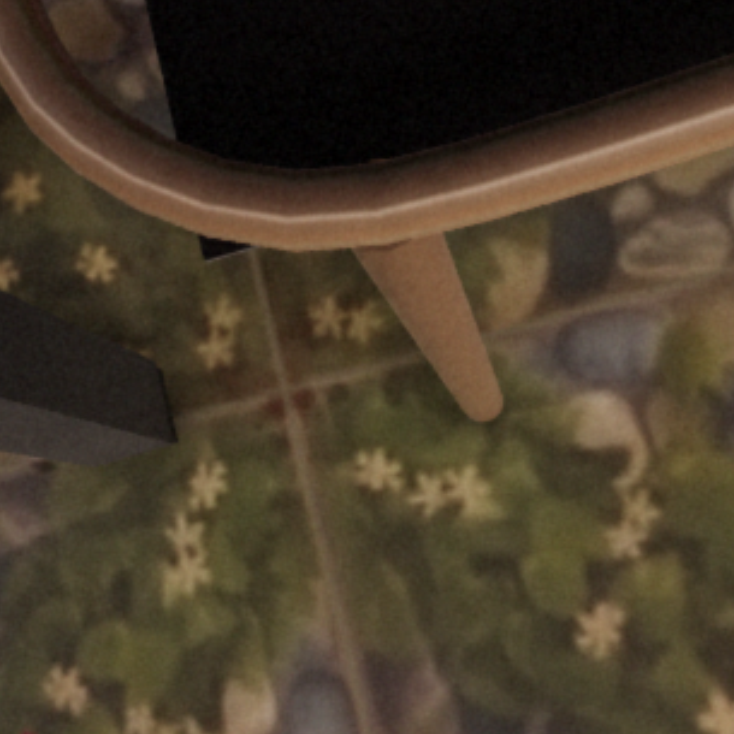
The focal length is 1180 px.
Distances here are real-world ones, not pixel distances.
**Give an estimate of the distance between pixel 465,388 and pixel 128,444. Reply in plain English.**
About 17.5 centimetres.

**Identify whichever of pixel 128,444 and pixel 506,174 lies farther from the camera. Reply in plain English.**
Pixel 128,444, by depth.

**Measure the straight-line distance from pixel 369,215 to pixel 706,148. Reply in plain English.**
6.4 centimetres

**What's the depth of pixel 561,133 in this frame? Reply in plain English.**
I'd estimate 22.4 centimetres.

**Tell me the distance from the camera to pixel 706,148. Reply in plain English.**
About 22.6 centimetres from the camera.

**Which one is closer to the lens, pixel 152,135 or pixel 465,388, in this image? Reply in plain English.**
Pixel 152,135, by the look of it.

**Give me the depth of pixel 369,215. Reply in plain English.**
The camera is 22.8 centimetres from pixel 369,215.

